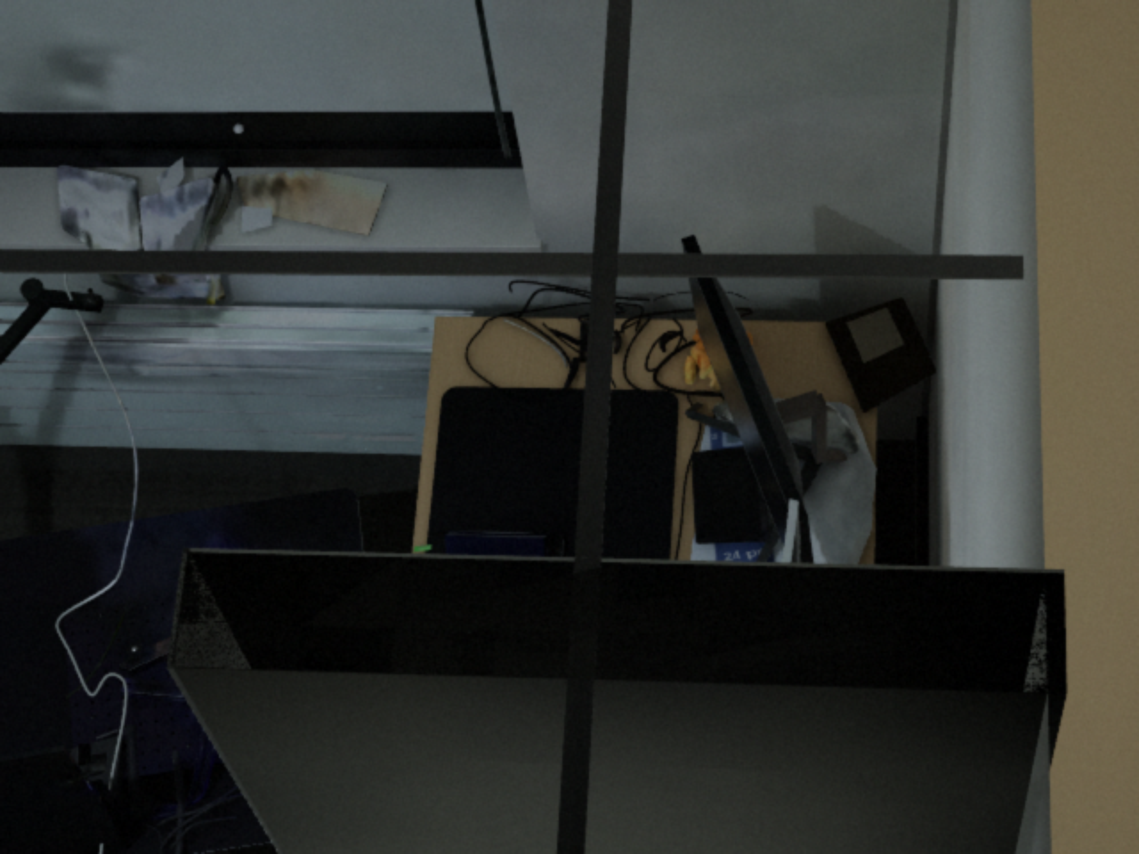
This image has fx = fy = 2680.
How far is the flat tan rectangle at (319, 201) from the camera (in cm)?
481.6
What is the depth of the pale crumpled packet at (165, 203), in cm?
469.9
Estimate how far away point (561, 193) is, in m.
4.517
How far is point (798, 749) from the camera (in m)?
2.216
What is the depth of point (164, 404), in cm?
504.2
